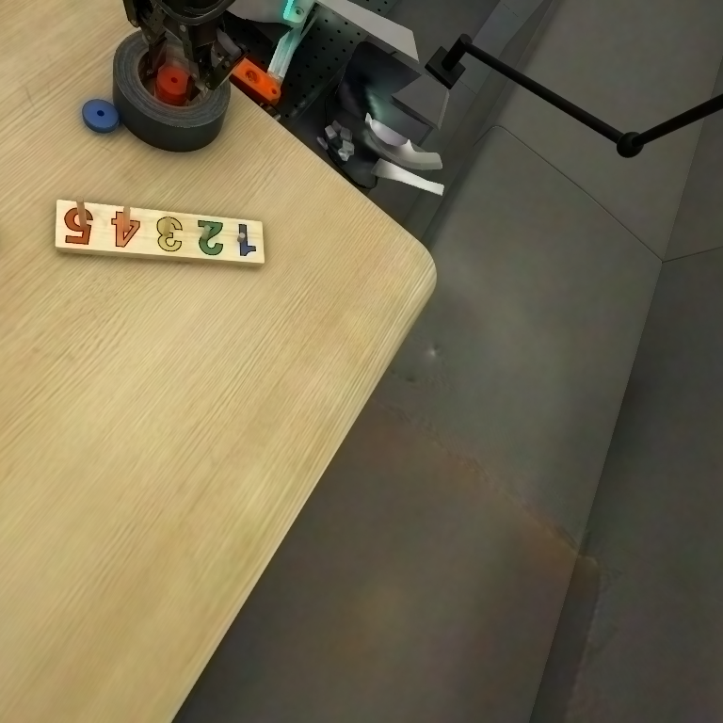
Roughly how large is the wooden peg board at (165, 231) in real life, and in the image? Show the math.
Real size ≈ 21.5 cm
Edges: (55, 223), (262, 238)
Size in pixels = √((262 − 55)² + (238 − 223)²) = 208 px
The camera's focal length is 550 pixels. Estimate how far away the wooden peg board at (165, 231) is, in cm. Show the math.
Distance from the camera = focal length × real size ÷ size in pixels = 550 × 21.5 ÷ 208 = 56.9 cm
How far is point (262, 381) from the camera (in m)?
0.611
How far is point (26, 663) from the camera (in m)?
0.469
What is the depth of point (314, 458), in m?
0.611
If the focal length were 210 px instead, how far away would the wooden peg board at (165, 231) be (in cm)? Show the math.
Distance from the camera = focal length × real size ÷ size in pixels = 210 × 21.5 ÷ 208 = 21.7 cm
